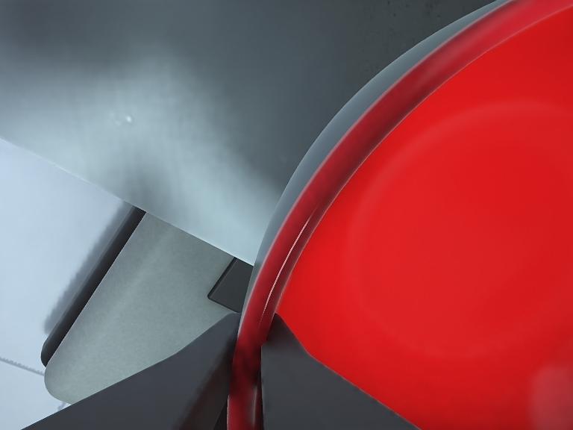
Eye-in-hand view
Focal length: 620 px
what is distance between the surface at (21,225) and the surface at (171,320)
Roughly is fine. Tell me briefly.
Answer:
I'd say 33 centimetres.
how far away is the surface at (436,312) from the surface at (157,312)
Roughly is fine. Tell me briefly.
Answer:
Around 80 centimetres, point to point.
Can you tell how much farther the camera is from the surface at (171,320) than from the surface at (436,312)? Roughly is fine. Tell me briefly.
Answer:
Roughly 77 centimetres.
